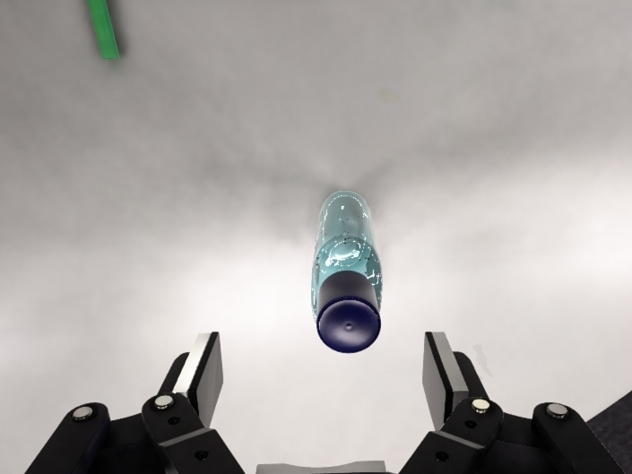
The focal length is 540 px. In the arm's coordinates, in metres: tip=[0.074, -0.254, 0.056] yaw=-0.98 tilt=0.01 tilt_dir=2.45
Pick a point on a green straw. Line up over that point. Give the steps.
Green straw: at (105, 45)
Spot straight below the gripper: (324, 339)
Offset right in the image ≈ -0.111 m
Offset up in the image ≈ 0.104 m
Image right, in the arm's axes = (cos(yaw), sin(yaw)) = (cos(-0.98), sin(-0.98)) = (0.557, -0.830)
Image up, in the arm's axes = (-sin(yaw), cos(yaw)) = (0.830, 0.557)
Move = offset right × image right + offset up × image up = -0.111 × (0.557, -0.830) + 0.104 × (0.830, 0.557) = (0.024, 0.150) m
Goal = tip + move = (0.074, -0.254) + (0.024, 0.150) = (0.098, -0.104) m
Distance to move = √(0.024² + 0.150²) = 0.152 m
Already lined up (within 0.02 m)? 0.152 ≥ 0.02, so no
